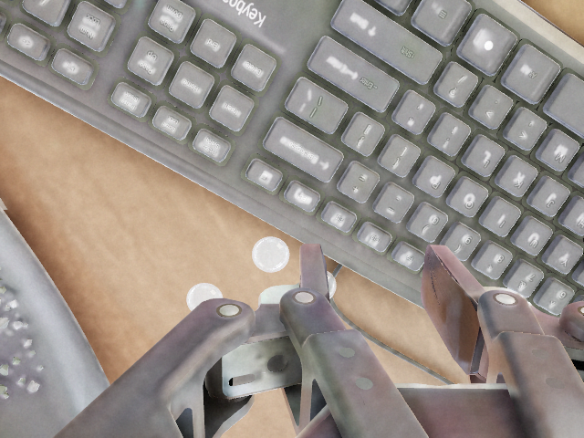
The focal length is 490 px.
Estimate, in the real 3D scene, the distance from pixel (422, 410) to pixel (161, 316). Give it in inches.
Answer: 8.0
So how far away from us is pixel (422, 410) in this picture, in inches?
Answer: 3.5
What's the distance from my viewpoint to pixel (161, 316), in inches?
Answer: 10.5
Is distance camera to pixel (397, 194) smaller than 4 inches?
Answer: No
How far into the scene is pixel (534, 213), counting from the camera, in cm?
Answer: 23.1
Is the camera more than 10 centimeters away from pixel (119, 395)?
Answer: No
